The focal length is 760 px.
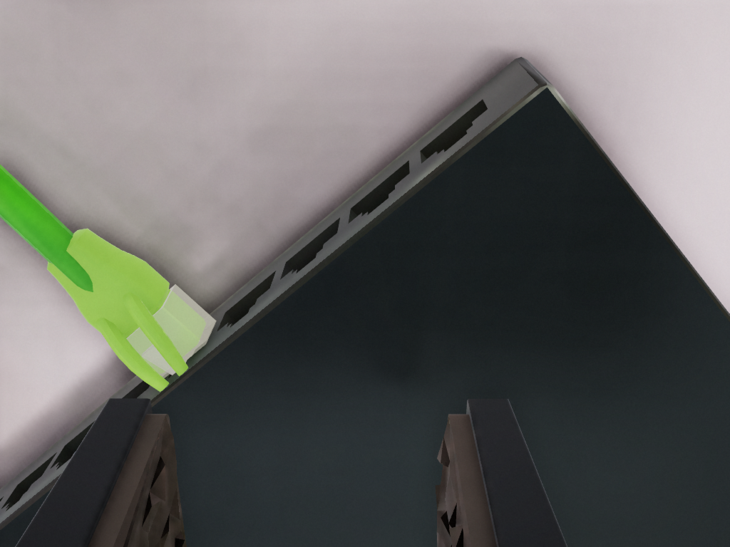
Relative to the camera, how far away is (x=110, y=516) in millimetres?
62

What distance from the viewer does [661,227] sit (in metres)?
0.10

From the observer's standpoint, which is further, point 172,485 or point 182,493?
point 182,493

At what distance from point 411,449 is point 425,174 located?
4.6 centimetres

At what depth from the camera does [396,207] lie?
0.340 ft

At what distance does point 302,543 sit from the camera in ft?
0.43

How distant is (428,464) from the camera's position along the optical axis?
0.12m

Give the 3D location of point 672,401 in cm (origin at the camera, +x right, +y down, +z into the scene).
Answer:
(4.8, 2.0, 11.7)

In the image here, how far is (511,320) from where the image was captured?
0.11 metres

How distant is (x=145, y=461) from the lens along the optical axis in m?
0.07

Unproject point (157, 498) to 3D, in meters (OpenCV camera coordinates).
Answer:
(-0.019, 0.020, 0.068)

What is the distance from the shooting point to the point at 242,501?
0.415 ft

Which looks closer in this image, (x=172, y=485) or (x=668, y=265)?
(x=172, y=485)

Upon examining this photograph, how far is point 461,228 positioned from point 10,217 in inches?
2.60

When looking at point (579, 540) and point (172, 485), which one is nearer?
point (172, 485)

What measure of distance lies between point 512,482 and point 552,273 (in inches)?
1.94

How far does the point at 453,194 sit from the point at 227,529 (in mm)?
70
